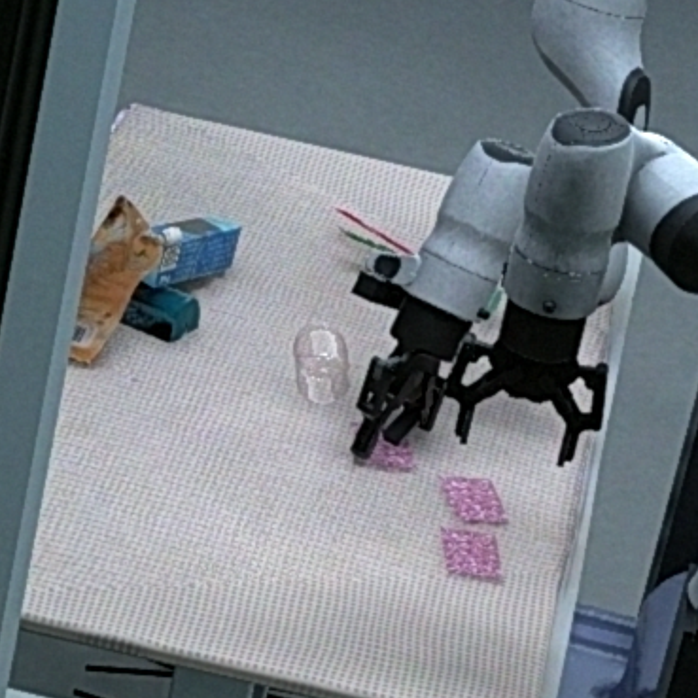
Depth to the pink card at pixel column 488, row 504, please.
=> The depth is 4.26 metres.
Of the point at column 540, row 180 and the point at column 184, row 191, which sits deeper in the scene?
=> The point at column 184, row 191 is the more distant one.
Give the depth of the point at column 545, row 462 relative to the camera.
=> The camera is 4.37 metres from the point at column 545, row 462.
